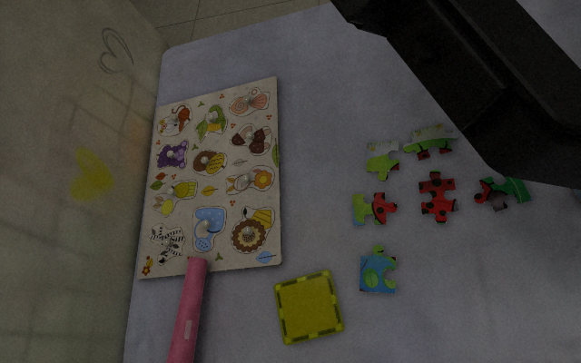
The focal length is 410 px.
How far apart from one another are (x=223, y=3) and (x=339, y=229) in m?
1.68

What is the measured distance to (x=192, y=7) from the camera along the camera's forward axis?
1962 millimetres

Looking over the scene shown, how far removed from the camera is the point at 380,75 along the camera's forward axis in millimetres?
584

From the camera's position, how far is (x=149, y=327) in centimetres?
55.5

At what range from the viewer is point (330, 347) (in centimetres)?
46.9

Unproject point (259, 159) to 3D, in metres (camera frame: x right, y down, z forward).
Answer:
(-0.045, -0.032, 0.591)

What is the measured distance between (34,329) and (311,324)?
0.31 metres

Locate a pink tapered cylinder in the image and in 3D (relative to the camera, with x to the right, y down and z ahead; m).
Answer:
(186,345), at (-0.124, 0.196, 0.492)

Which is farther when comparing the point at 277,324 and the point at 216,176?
the point at 216,176

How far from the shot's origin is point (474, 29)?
0.27 metres

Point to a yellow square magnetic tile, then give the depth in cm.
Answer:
(319, 312), 48.3 cm

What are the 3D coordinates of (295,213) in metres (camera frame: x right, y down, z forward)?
(0.007, 0.043, 0.547)

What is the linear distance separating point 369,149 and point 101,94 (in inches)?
15.61

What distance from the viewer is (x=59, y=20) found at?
0.55 m

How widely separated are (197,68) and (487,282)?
553 mm

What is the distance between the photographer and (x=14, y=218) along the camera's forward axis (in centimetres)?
44.4

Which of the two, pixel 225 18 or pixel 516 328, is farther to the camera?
pixel 225 18

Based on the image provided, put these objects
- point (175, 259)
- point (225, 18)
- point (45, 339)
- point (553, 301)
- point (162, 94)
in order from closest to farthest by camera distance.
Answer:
1. point (553, 301)
2. point (45, 339)
3. point (175, 259)
4. point (162, 94)
5. point (225, 18)

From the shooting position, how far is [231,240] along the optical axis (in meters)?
0.56
